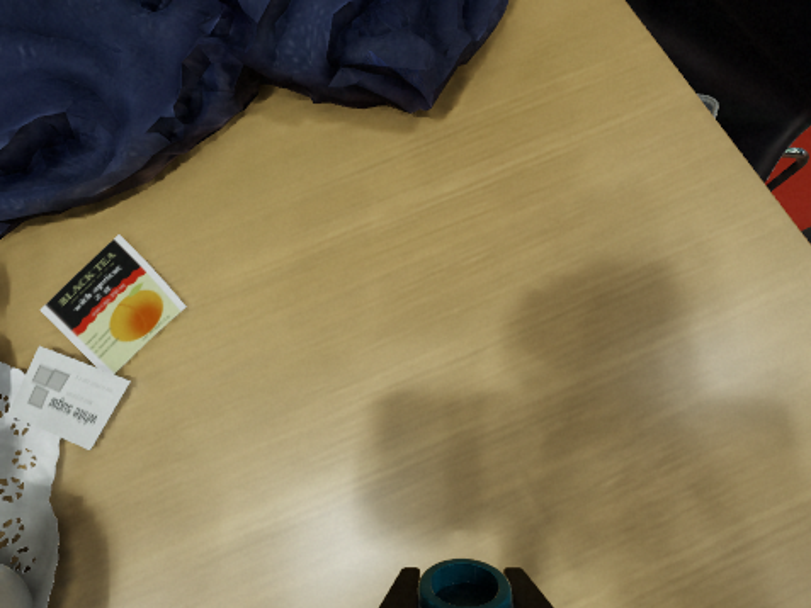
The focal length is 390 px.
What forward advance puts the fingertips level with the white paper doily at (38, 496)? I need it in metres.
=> Approximately 0.099 m.
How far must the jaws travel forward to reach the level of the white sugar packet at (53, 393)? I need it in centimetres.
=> Still 11.8 cm.
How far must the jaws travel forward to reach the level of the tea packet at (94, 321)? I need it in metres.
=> The tea packet at (94, 321): 0.136 m.
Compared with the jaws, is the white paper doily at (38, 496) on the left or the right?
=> I'm going with left.
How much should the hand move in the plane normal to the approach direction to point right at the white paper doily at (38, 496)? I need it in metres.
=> The gripper should go 0.204 m to the left and 0.046 m down.
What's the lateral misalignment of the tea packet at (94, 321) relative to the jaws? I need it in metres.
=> It comes to 0.192 m to the left.
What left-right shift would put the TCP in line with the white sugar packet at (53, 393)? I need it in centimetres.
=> Best guess: 20.4 cm to the left.
